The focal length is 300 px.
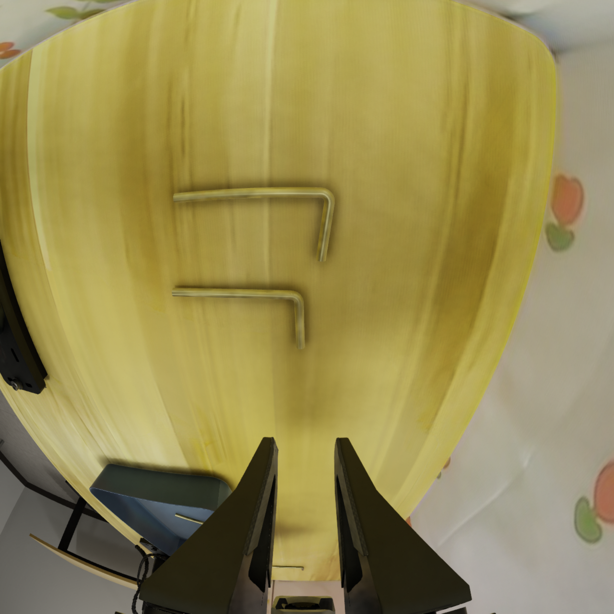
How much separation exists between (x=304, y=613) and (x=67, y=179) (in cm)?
27.7

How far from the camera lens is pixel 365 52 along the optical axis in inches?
4.34

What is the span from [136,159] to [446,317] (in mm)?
210

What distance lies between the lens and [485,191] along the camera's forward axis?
0.143m

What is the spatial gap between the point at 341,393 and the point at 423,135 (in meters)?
0.174

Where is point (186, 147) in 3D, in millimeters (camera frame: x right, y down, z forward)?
(-63, -84, 133)

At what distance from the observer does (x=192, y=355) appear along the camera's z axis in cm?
19.3

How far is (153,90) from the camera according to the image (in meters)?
0.116

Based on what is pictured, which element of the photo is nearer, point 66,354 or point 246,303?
point 246,303

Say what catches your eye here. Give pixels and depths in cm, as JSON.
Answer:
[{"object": "hex key", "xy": [326, 198], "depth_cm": 14.2}]

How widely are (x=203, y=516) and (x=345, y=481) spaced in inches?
14.37

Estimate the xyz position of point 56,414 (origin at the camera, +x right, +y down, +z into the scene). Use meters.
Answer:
(-0.280, 0.120, 0.237)

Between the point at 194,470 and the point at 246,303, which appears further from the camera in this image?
the point at 194,470

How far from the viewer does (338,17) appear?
101 millimetres

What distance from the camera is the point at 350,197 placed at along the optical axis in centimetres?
14.7

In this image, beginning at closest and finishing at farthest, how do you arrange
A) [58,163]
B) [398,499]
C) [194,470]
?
[58,163]
[194,470]
[398,499]

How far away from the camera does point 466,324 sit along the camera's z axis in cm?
18.4

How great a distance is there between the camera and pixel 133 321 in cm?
18.1
